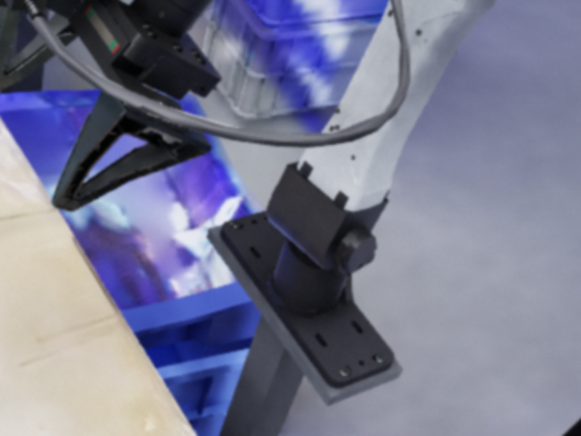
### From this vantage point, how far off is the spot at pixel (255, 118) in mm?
2371 millimeters

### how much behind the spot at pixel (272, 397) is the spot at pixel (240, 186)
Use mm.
327 millimeters

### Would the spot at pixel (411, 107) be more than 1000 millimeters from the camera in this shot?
No

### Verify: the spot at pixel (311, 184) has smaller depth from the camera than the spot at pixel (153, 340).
Yes

